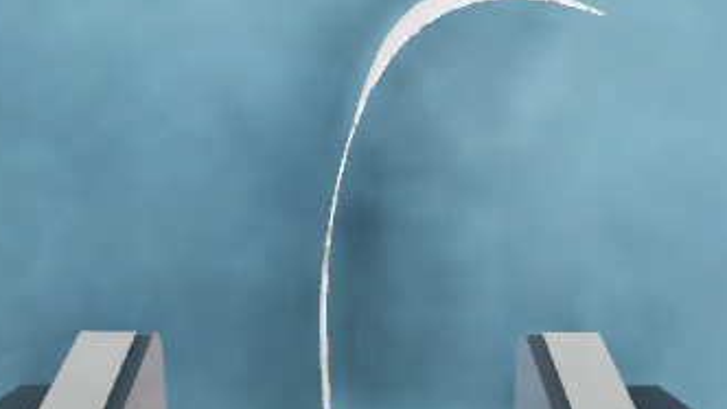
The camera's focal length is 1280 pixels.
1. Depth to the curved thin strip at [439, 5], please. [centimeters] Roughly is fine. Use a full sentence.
The depth at the curved thin strip at [439, 5] is 12 centimetres.
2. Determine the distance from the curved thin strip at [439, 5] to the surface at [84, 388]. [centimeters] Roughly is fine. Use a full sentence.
The straight-line distance between the curved thin strip at [439, 5] and the surface at [84, 388] is 5 centimetres.
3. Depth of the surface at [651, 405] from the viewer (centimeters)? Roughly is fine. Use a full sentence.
The surface at [651, 405] has a depth from the camera of 11 centimetres.
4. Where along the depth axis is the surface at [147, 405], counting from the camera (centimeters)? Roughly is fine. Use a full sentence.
From the viewpoint of this photo, the surface at [147, 405] is 11 centimetres away.
